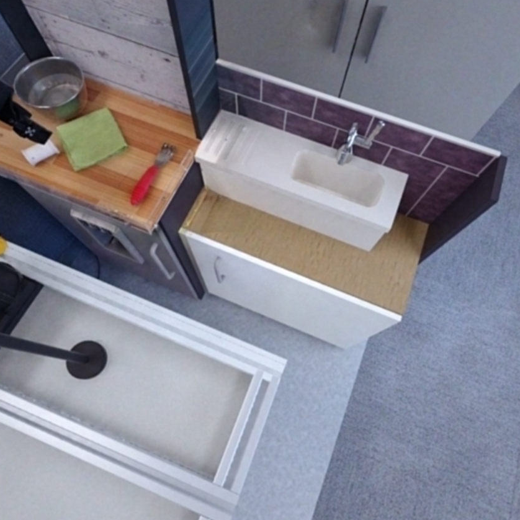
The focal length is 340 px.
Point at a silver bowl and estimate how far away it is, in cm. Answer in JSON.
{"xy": [64, 91], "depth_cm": 67.8}
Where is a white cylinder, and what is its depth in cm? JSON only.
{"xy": [33, 151], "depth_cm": 59.9}
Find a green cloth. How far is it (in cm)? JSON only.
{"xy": [97, 140], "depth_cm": 63.4}
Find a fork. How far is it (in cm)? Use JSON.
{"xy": [142, 185], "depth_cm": 59.5}
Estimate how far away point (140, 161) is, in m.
0.63
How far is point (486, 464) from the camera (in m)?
0.98
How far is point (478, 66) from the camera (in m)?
0.91
